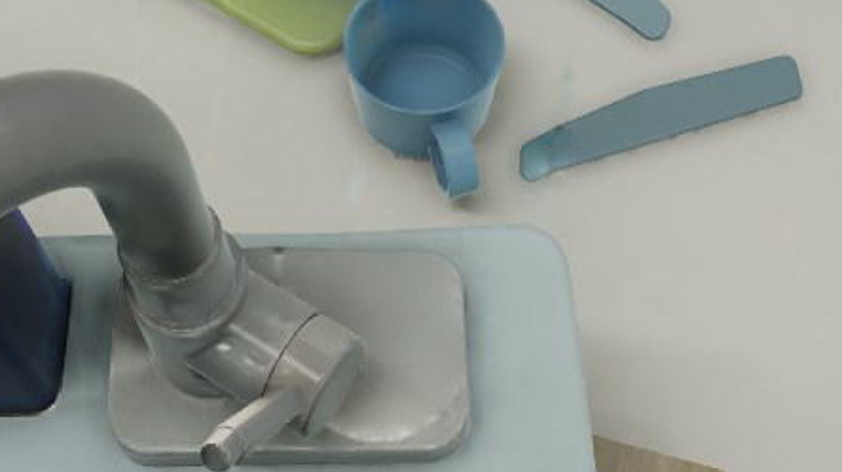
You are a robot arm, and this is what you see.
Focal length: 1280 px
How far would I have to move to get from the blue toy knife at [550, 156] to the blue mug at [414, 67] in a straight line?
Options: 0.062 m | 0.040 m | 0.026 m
0.062 m
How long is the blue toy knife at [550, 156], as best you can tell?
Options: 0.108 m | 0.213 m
0.108 m
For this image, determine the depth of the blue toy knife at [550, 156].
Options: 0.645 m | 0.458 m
0.458 m
